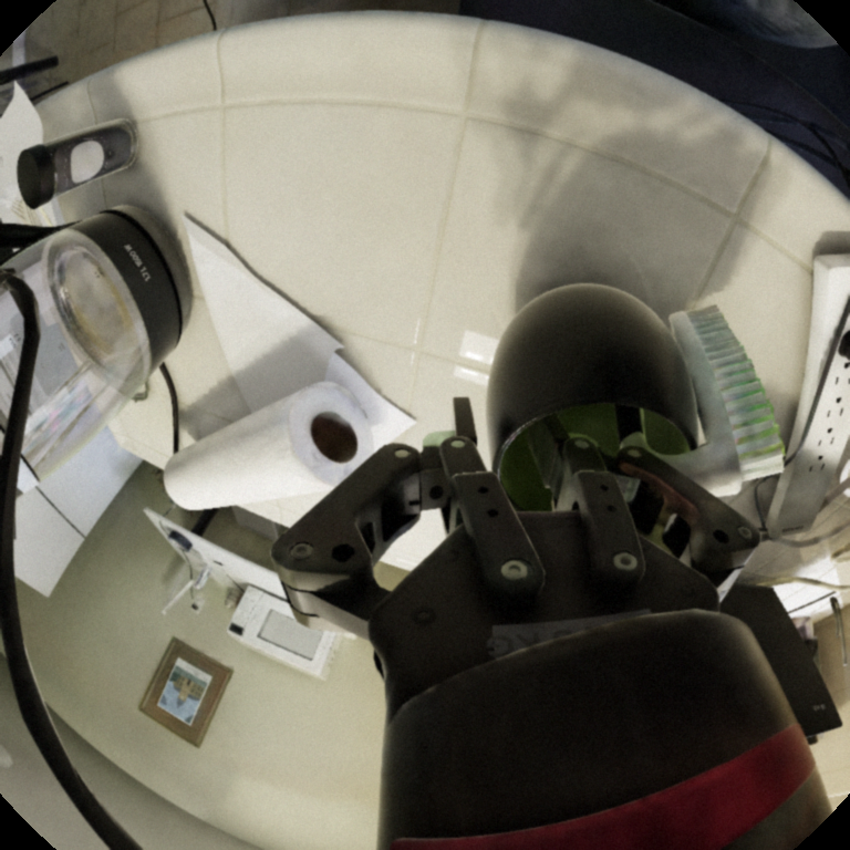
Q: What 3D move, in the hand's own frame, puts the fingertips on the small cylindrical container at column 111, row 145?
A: 0.255 m to the left, 0.178 m up and 0.072 m forward
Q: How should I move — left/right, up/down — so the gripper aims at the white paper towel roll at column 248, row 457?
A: 0.170 m to the left and 0.073 m down
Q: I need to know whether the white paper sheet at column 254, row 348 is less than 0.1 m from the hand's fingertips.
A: no
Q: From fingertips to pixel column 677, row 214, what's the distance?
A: roughly 0.148 m
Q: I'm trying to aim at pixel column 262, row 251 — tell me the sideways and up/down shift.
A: 0.147 m to the left and 0.074 m up
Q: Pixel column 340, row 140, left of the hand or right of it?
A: left
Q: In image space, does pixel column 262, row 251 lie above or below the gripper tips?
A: above
